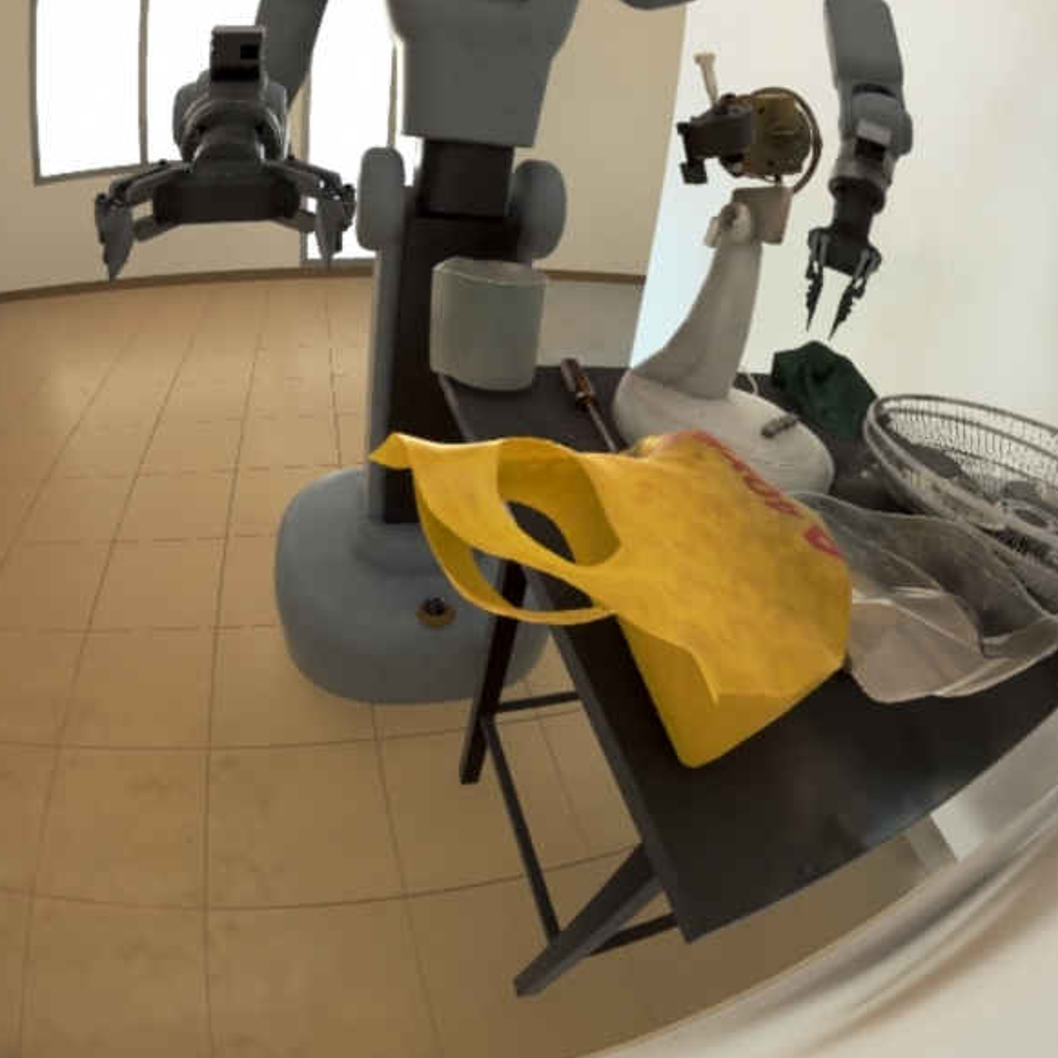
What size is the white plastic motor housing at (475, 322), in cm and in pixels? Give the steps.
Actual size ≈ 11.0 cm
Edge pixels: (431, 316), (540, 331)
Size in pixels = √((540 − 431)² + (331 − 316)²) = 110 px
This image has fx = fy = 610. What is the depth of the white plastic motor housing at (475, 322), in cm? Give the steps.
Distance from the camera = focal length × actual size ÷ size in pixels = 610 × 11.0 ÷ 110 = 61.0 cm
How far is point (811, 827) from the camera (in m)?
0.229
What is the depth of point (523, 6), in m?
0.575
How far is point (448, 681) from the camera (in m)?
1.024
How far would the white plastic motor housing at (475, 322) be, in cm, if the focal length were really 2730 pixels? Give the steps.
Distance from the camera = focal length × actual size ÷ size in pixels = 2730 × 11.0 ÷ 110 = 273.0 cm
